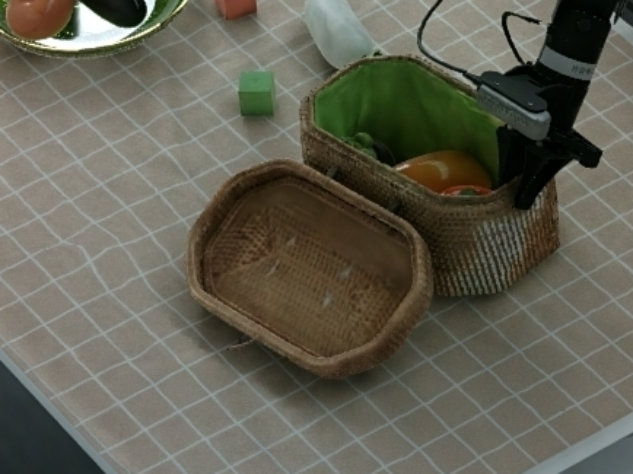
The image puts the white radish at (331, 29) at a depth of 4.67 m.
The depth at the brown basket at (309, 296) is 4.39 m.
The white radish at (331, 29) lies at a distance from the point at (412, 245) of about 0.41 m.
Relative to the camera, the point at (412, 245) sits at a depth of 4.34 m.
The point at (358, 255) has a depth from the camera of 4.39 m.
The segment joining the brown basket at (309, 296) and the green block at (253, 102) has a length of 0.33 m.
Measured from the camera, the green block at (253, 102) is 4.65 m away.
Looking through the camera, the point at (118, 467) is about 4.29 m away.
